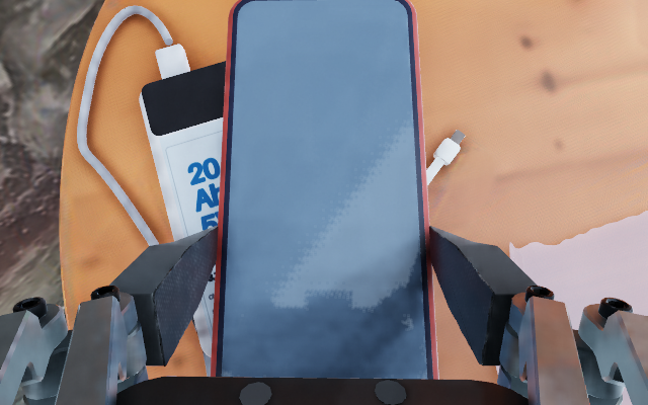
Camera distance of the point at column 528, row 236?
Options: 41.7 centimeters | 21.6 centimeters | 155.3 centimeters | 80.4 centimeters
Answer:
21.6 centimeters
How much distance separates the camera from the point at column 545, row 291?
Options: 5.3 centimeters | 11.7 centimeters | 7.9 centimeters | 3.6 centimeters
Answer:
7.9 centimeters
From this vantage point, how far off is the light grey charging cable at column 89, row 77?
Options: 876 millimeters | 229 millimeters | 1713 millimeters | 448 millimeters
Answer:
229 millimeters
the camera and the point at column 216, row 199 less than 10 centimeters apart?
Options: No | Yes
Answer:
No
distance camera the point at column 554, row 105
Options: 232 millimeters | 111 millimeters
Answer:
232 millimeters
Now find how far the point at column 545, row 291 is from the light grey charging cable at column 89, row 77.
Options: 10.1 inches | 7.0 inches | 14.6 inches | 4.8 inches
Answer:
10.1 inches
